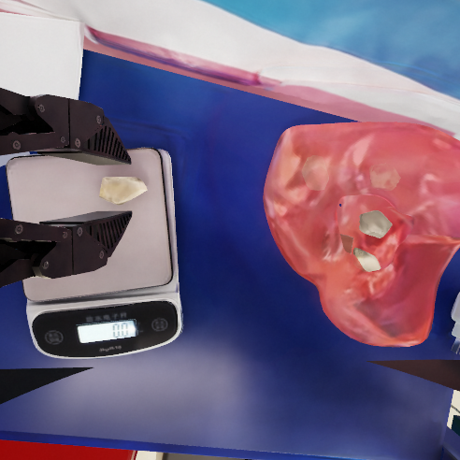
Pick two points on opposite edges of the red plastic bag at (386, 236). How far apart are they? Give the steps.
True size ~ 22.3 cm
Edges: (344, 333), (434, 129)
Size in pixels = sqrt((434 - 344)**2 + (333 - 129)**2) = 223 px
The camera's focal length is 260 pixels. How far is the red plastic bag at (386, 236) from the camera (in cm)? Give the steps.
Depth = focal length * true size / size in pixels = 260 * 22.3 / 223 = 26.0 cm
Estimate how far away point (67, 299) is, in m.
0.235
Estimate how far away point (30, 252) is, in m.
0.111
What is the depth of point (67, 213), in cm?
22.0
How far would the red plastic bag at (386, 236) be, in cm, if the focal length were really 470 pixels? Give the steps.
Depth = focal length * true size / size in pixels = 470 * 22.3 / 223 = 47.0 cm
